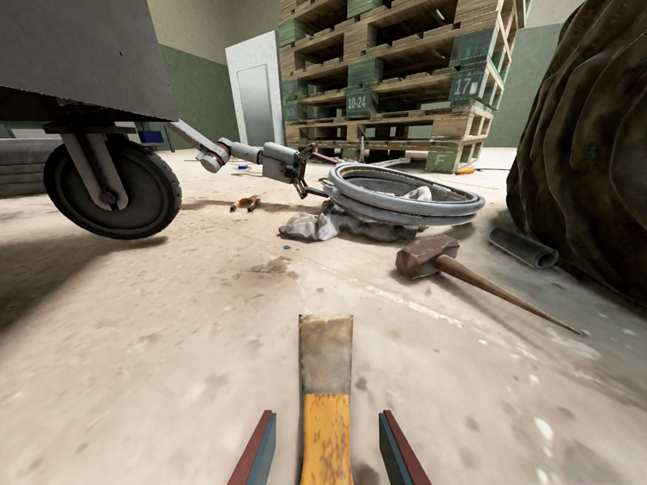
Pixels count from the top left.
Please compare the large grey ring at (364, 201) and the sledgehammer at (434, 257) and say which is nearer to the camera. Answer: The sledgehammer.
Give me the range from the camera to the metal scraper at (325, 440). Measure in cm. No need to be exact. Answer: 13cm.
How far would I have to move to get from the sledgehammer at (434, 257) to the large grey ring at (364, 201) in a straight line? Measure in cm. No need to be exact. Answer: 16cm.
